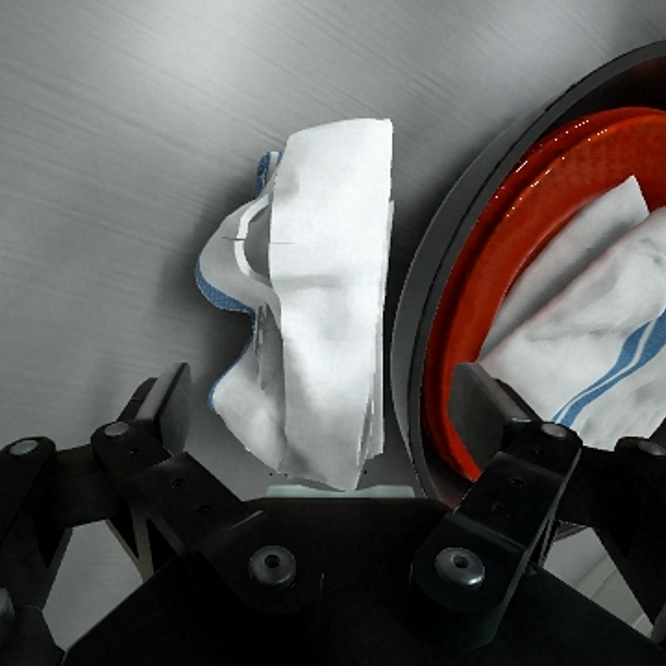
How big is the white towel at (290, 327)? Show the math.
True size ≈ 13.7 cm
Endpoints: (284, 473), (299, 131)
Size in the image = √((299 - 284)² + (473 - 131)²) = 342 px
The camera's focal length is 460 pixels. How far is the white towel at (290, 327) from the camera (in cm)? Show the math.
Distance = focal length × true size / size in the image = 460 × 13.7 / 342 = 18.4 cm
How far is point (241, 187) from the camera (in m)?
0.219
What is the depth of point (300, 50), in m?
0.208
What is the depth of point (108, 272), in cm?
20.9
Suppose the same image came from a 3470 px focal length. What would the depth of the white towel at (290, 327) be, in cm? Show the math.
Distance = focal length × true size / size in the image = 3470 × 13.7 / 342 = 139.0 cm
